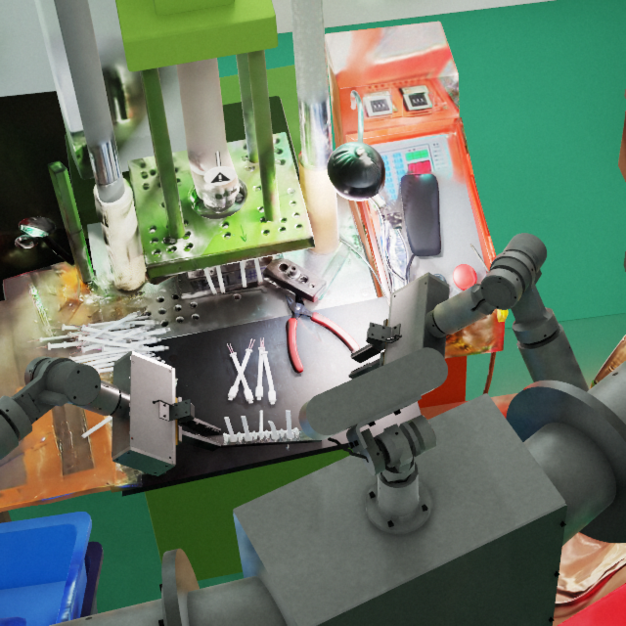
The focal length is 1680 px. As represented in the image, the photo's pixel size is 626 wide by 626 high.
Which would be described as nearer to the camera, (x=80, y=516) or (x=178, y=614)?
(x=178, y=614)

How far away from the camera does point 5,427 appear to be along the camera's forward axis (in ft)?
7.337

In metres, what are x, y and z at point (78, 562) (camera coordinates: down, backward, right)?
(0.381, -2.560, -0.358)

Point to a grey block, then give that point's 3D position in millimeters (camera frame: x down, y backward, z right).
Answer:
[307, 288], at (-40, -2684, -9)

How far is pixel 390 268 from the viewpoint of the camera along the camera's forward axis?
2766 millimetres

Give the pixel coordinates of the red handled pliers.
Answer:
[347,340]

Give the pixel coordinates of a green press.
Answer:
[257, 215]

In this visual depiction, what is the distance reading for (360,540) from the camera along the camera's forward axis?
5.901ft

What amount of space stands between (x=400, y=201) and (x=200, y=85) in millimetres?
522

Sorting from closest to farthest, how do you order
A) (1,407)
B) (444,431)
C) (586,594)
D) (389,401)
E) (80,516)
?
(389,401) < (444,431) < (1,407) < (80,516) < (586,594)

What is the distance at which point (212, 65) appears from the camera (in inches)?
94.83

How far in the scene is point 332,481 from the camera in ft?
6.059

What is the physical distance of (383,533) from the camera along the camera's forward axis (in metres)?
1.802

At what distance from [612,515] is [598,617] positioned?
0.816m

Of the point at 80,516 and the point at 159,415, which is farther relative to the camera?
the point at 80,516

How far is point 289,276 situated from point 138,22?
0.574m

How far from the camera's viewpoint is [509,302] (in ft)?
7.598

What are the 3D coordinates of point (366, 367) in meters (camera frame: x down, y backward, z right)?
(0.080, -2.486, 0.079)

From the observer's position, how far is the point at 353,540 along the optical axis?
179.9cm

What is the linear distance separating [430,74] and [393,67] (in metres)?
0.065
